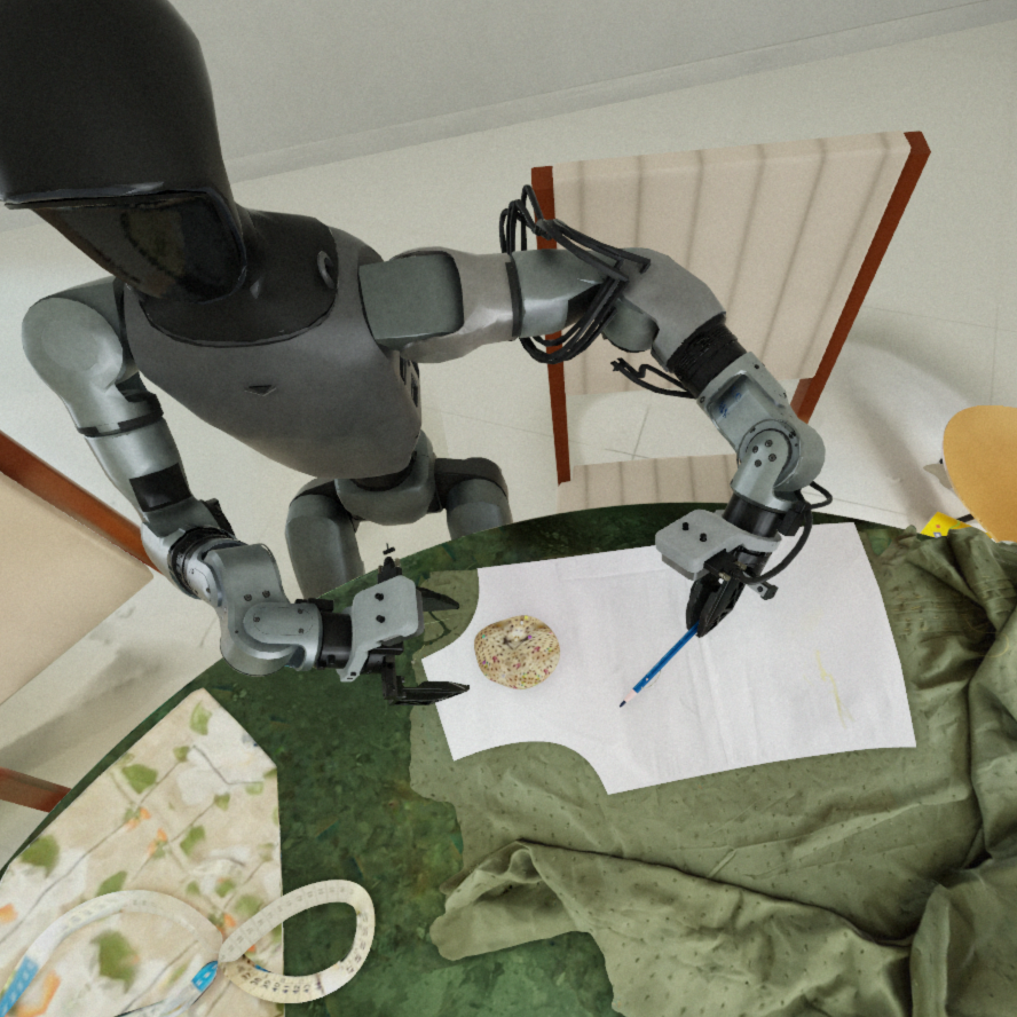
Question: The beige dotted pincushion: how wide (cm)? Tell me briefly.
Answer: I'd put it at 8.6 cm.

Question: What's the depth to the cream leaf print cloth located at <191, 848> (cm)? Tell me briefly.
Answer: Estimated at 58.4 cm.

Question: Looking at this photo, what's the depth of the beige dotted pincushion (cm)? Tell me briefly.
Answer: It's roughly 61.4 cm from the lens.

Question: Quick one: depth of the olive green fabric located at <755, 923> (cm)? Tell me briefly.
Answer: The olive green fabric located at <755, 923> sits about 52.1 cm away.

